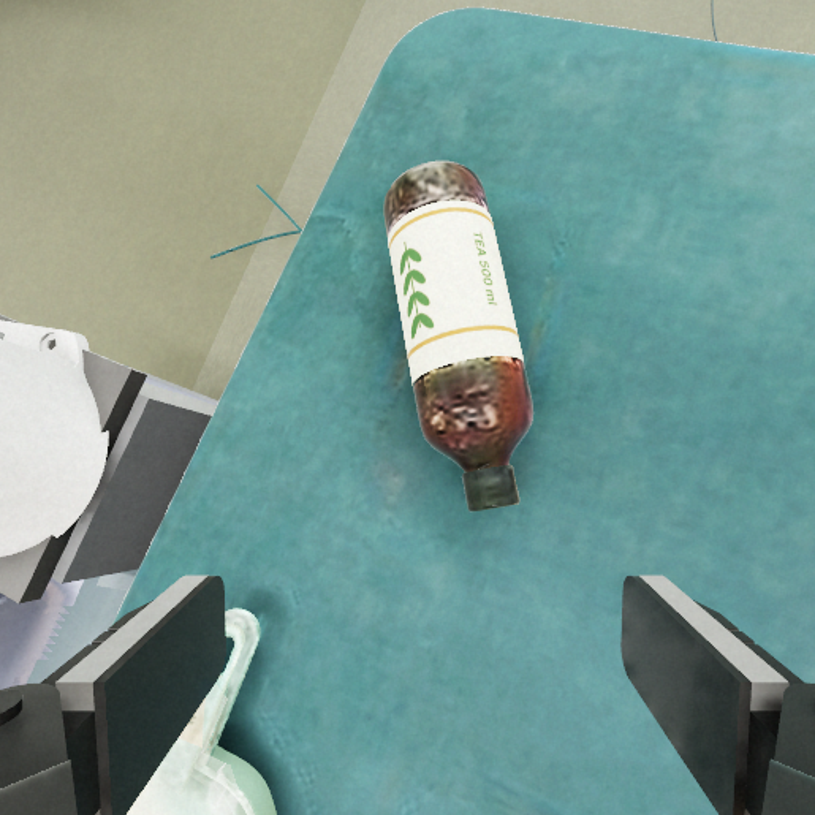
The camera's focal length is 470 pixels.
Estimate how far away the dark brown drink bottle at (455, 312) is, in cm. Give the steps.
True span ≈ 17.2 cm
Edge pixels: (426, 163), (487, 468)
Apparent span = √((487 - 426)² + (468 - 163)²) = 311 px
Depth = focal length × true span / apparent span = 470 × 17.2 / 311 = 26.0 cm
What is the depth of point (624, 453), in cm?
28.0
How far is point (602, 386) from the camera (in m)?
0.290
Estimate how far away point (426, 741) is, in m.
0.270
